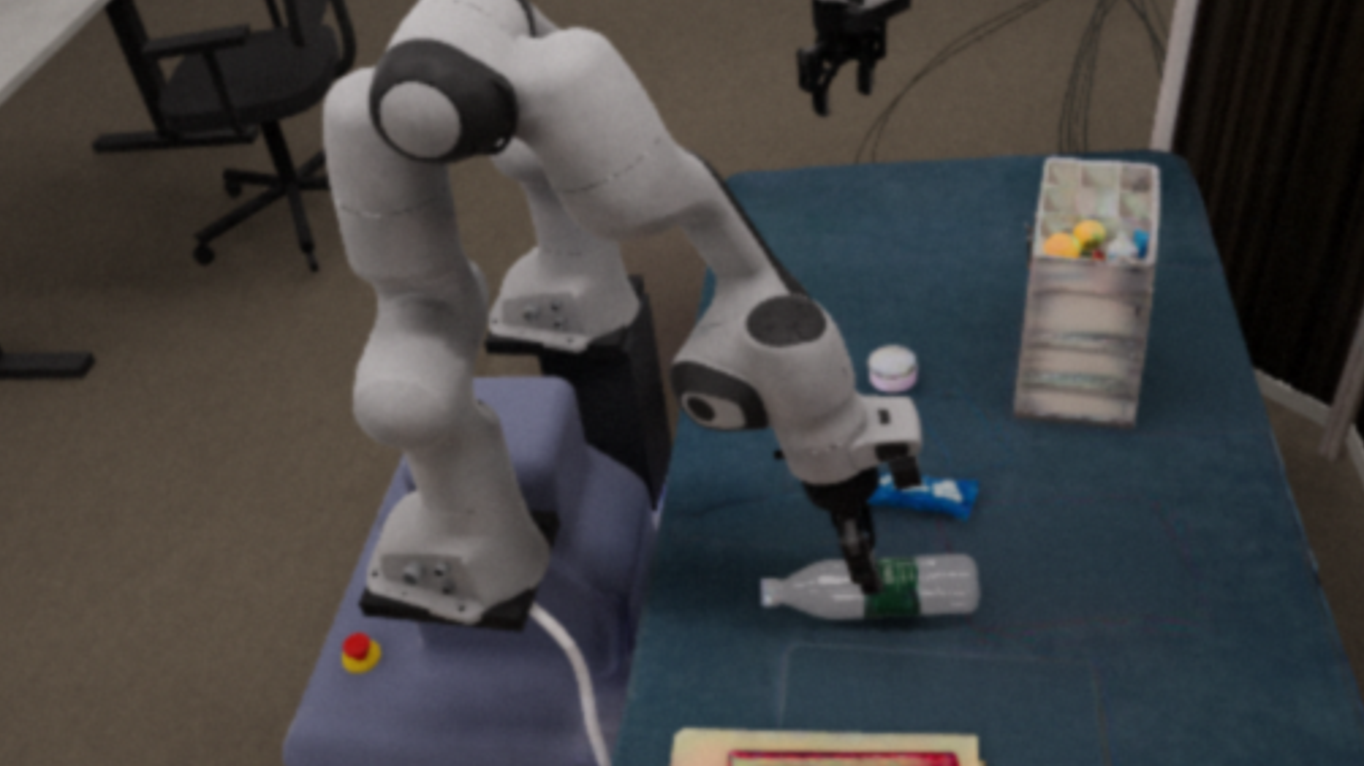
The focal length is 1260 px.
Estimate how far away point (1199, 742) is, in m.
1.198
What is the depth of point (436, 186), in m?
1.142
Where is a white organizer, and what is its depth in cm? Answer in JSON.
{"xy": [1080, 311], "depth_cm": 143.2}
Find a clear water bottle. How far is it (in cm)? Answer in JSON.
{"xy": [811, 585], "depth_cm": 135.2}
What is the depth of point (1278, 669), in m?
1.242
